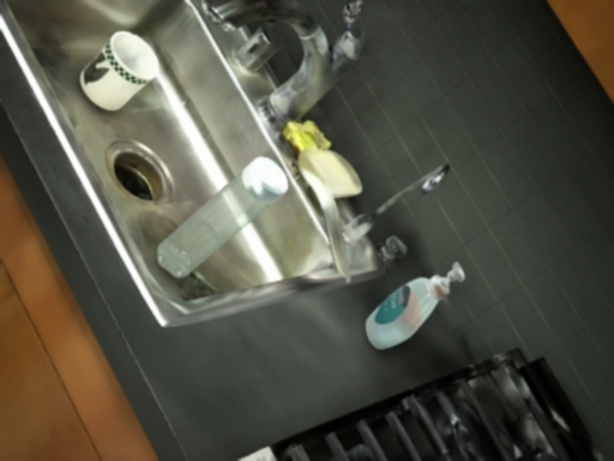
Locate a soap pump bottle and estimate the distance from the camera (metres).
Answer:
(411, 301), 1.772 metres

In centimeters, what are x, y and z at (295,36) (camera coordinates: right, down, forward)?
(-1.8, -29.9, 207.8)

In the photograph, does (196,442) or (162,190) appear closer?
(196,442)

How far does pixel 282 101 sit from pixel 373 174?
195 mm

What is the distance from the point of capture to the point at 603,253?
181.6 cm

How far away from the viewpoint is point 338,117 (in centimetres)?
204.7

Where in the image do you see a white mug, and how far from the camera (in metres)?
[115,63], 1.849 metres

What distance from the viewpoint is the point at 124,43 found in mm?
1907

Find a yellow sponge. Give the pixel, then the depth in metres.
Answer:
(302, 132), 1.934 metres

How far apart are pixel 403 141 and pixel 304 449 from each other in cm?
63.4

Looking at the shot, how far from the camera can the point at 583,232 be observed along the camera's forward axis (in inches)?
72.05

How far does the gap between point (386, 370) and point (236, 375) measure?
28.5 centimetres

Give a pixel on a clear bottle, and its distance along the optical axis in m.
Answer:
(211,221), 1.736 m

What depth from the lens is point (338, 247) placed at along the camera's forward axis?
1867 mm

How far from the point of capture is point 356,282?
6.147 feet

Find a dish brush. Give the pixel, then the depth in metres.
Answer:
(329,187), 1.904 metres

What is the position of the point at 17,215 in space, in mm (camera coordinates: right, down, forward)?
(-351, -18, 1628)

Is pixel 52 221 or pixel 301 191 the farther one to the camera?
pixel 301 191

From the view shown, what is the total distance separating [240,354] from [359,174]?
50.0 centimetres

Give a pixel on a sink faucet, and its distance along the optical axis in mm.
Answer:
(307, 84), 1896 mm

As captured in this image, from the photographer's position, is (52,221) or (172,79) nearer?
(52,221)

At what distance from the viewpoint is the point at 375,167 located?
2017 mm

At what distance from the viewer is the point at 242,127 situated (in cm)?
195.2
